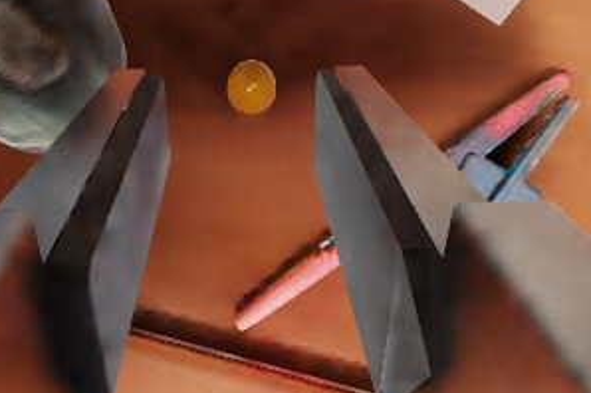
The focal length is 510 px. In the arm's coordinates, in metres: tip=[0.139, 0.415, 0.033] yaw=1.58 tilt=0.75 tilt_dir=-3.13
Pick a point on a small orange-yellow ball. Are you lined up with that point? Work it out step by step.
Small orange-yellow ball: pixel (258, 86)
Spot straight below the gripper: (241, 171)
Error right in the picture ≈ 0.004 m
Error up in the picture ≈ 0.016 m
Picture right, in the arm's axes = (cos(yaw), sin(yaw)) = (cos(1.58), sin(1.58)) = (-0.009, 1.000)
Picture up, in the arm's axes = (-sin(yaw), cos(yaw)) = (-1.000, -0.009)
Move = error right * picture right + error up * picture up = 0.004 * (-0.009, 1.000) + 0.016 * (-1.000, -0.009) = (-0.016, 0.004) m
New position = tip + move = (0.139, 0.415) + (-0.016, 0.004) = (0.123, 0.419) m
Distance to move = sqrt((-0.016)^2 + 0.004^2) = 0.016 m
Lined up (within 0.02 m)? 0.016 < 0.02, so yes
